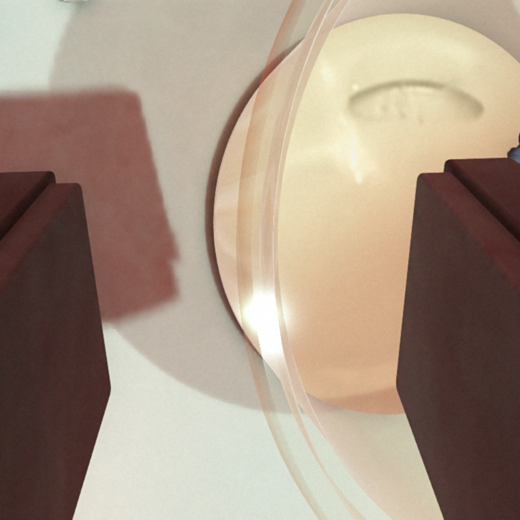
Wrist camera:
**Question:** How much farther forward along the gripper's axis is point [344, 130] than the fingertips? Answer in a sentence.
**Answer:** The remaining forward travel before the fingers are even with point [344, 130] is 3.3in.

**Question:** pointing at point [323, 74]: required horizontal and vertical move
Answer in a sentence.
**Answer:** Lining the jaws up with point [323, 74] requires a translation of 0.7in right and 0.4in up.

**Question:** hand lined up w/ point [344, 58] to within 2in?
**Answer:** Yes.

**Question:** How far into the scene is point [323, 74], counting from the camera? Answer in a sentence.
**Answer:** From the look of it, point [323, 74] is 5.6in from the camera.

**Question:** Would the gripper still be short of point [344, 58] after advancing 6in in the direction it points?
**Answer:** No.

**Question:** From the jaws, how far left or right is point [344, 130]? Answer in a sentence.
**Answer:** To line the gripper up with point [344, 130], it needs to move 0.9in right.

